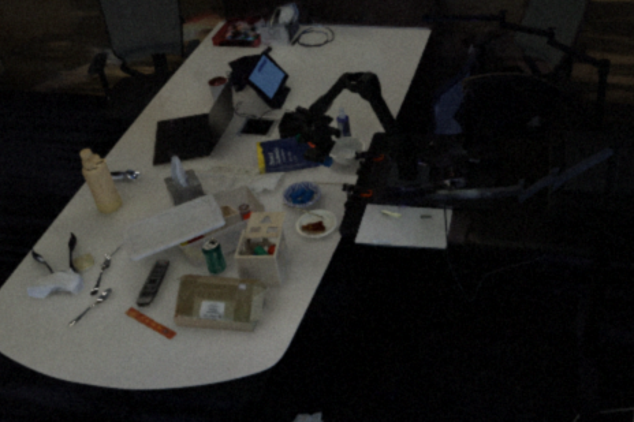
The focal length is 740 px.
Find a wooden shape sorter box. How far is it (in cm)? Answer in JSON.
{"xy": [267, 266], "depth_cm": 241.8}
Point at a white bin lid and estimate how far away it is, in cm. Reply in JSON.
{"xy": [146, 236], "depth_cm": 254.4}
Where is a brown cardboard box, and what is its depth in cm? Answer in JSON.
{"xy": [202, 292], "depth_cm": 234.0}
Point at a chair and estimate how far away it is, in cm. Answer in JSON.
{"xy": [155, 6], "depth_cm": 418.8}
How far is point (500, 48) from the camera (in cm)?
426.5
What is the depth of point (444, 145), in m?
2.83
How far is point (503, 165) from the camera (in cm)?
271.0
